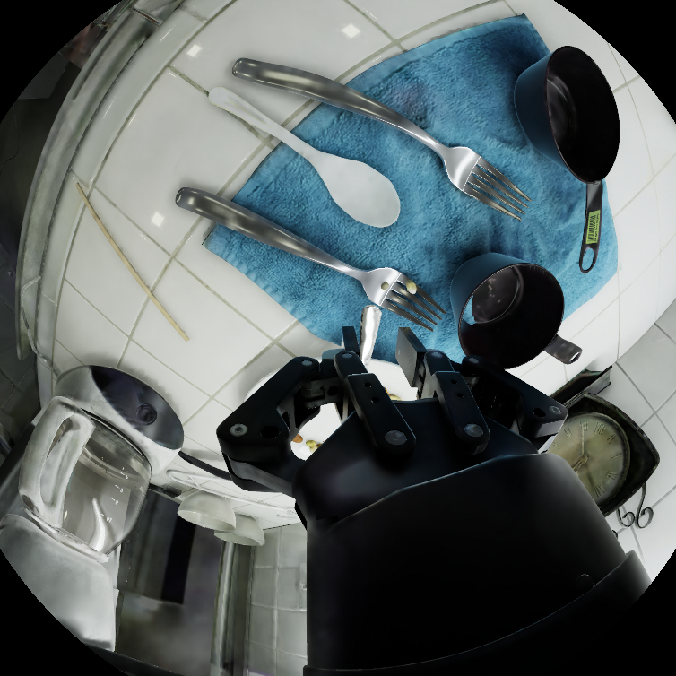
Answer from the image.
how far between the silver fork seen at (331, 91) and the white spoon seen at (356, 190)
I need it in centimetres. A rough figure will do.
7 cm
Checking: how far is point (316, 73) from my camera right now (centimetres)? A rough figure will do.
11 cm
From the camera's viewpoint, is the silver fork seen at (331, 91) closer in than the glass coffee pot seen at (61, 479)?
yep
